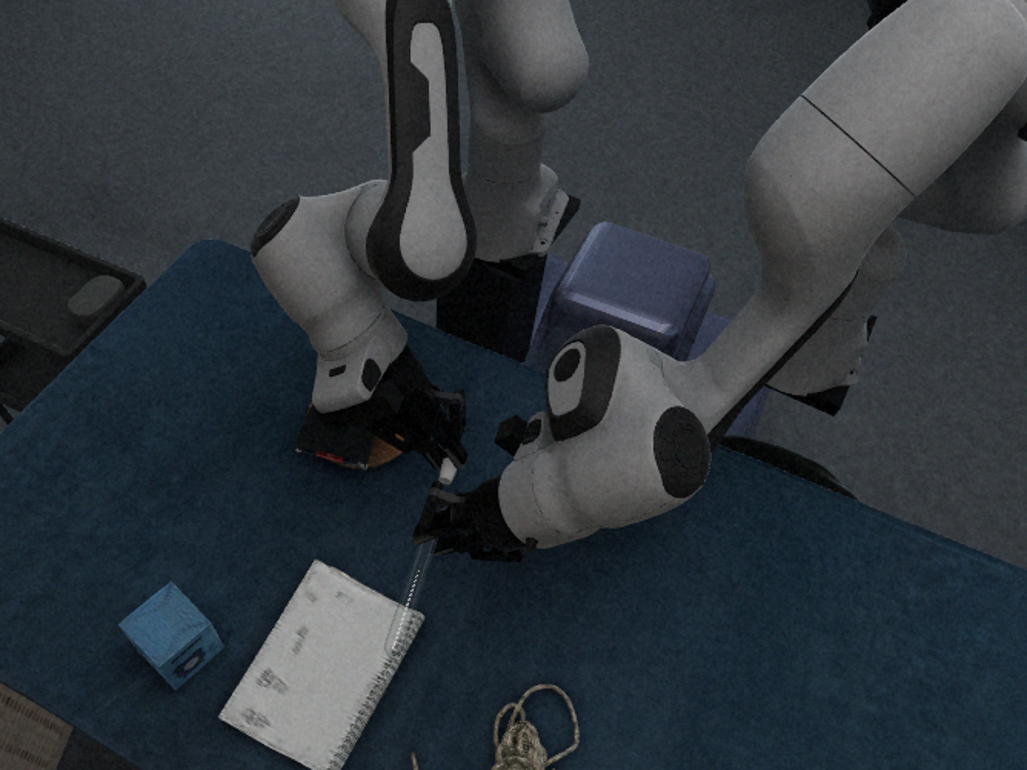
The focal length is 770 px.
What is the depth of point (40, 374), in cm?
161.4
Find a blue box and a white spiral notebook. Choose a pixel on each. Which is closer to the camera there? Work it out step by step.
Blue box: at (159, 638), depth ≈ 82.2 cm
White spiral notebook: at (335, 632), depth ≈ 90.7 cm
Depths: 82.2 < 90.7
Closer to the camera: blue box
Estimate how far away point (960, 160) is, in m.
0.748
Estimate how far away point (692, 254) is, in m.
1.235
